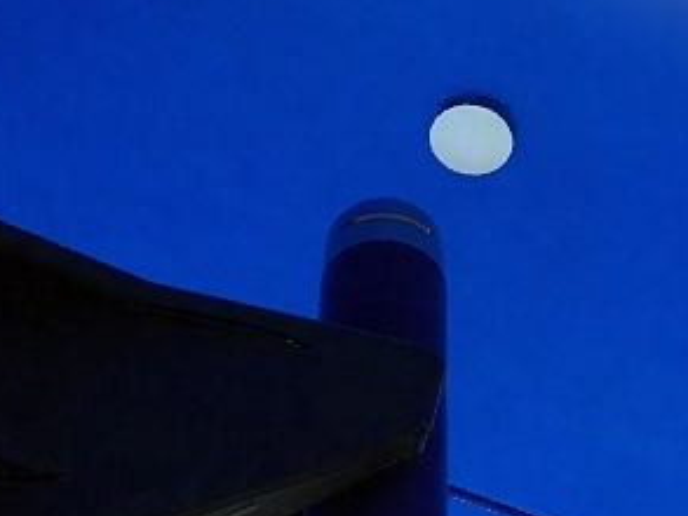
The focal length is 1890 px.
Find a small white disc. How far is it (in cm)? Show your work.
Position in the image: (473, 148)
Opposite edges: (429, 138), (511, 138)
Size in pixels = 511 - 429 = 82 px
Real size ≈ 1.2 cm
Distance from the camera = focal length × real size / size in pixels = 1890 × 1.2 / 82 = 27.7 cm
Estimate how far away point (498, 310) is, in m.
0.30
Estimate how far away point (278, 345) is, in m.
0.17
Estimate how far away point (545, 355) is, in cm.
30.2
